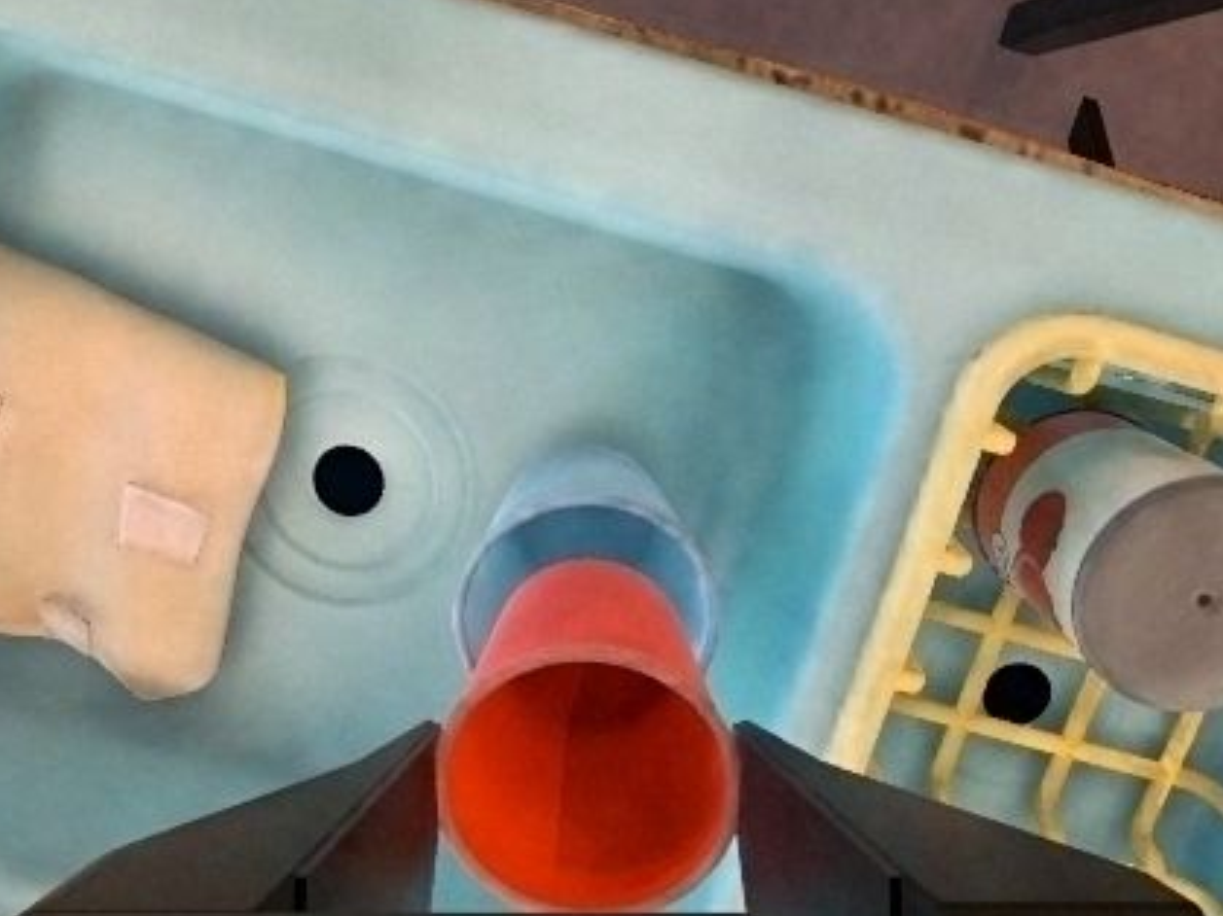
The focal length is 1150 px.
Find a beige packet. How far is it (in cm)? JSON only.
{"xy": [109, 424], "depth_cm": 25.8}
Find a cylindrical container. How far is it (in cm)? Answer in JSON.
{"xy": [1104, 459], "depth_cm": 22.6}
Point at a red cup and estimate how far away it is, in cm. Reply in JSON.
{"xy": [643, 794], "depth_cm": 18.4}
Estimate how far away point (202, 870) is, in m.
0.095
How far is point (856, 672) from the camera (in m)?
0.225
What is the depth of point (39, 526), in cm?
26.3
